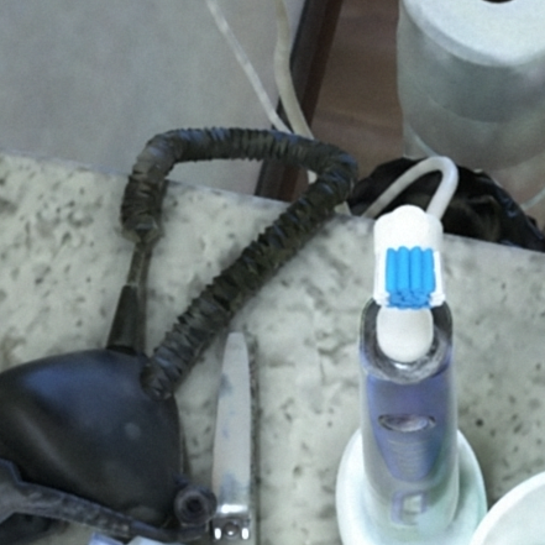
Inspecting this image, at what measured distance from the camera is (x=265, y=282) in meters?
0.596

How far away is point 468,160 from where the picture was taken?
1.320 metres

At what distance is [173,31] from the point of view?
1.051 meters

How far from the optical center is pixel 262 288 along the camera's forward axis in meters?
0.595

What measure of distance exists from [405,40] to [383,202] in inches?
23.52

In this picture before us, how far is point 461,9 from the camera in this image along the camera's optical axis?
1189 mm

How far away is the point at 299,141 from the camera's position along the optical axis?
643 mm

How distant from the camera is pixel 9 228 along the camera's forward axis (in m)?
0.610

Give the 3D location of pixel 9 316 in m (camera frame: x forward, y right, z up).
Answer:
(0.598, -0.087, -0.015)

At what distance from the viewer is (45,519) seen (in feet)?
1.830

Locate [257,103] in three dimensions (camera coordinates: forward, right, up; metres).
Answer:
(1.366, -0.011, 0.128)

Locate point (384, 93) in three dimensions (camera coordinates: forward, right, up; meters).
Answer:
(1.560, 0.097, 0.155)

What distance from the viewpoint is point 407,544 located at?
53.9cm
